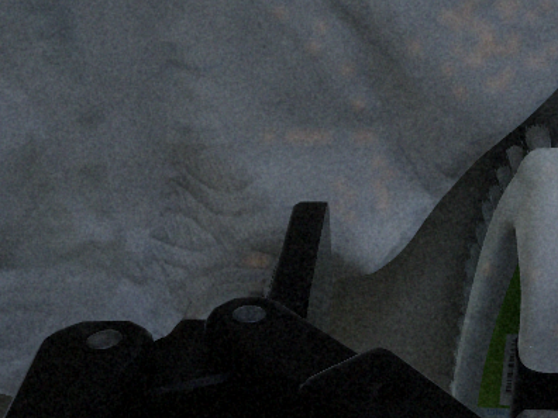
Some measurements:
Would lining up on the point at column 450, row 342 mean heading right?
No.
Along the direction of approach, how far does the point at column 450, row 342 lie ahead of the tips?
Approx. 56 mm.
